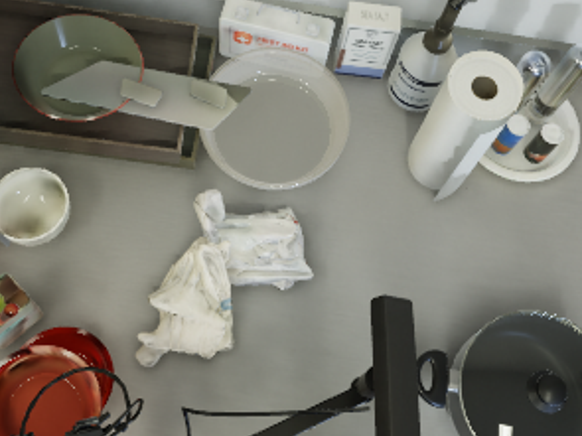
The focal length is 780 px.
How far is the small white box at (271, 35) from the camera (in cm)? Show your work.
Actual size ~ 19.9 cm
Edges: (219, 23), (329, 49)
Apparent size = sqrt((329 - 219)**2 + (49 - 23)**2) = 113 px
Distance = focal length * actual size / apparent size = 780 * 19.9 / 113 = 137.4 cm
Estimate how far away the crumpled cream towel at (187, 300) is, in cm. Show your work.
Actual size ~ 12.9 cm
Edges: (148, 302), (230, 299)
Apparent size = sqrt((230 - 148)**2 + (302 - 299)**2) = 82 px
Distance = focal length * actual size / apparent size = 780 * 12.9 / 82 = 122.7 cm
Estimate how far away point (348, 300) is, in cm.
131.1
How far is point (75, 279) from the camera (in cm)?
128.8
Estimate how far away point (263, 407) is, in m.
1.23
